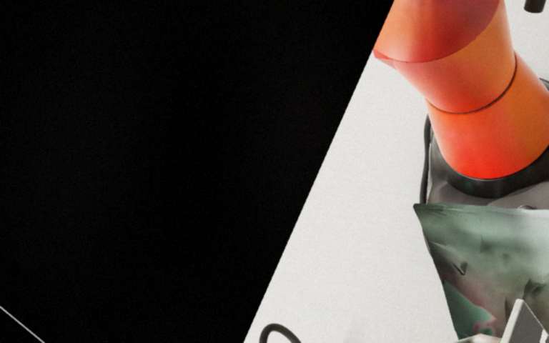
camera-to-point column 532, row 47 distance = 51 inches
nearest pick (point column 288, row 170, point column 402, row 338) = Point column 288, row 170
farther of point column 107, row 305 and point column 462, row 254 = Point column 462, row 254
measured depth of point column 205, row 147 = 24 inches
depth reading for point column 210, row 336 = 25 inches
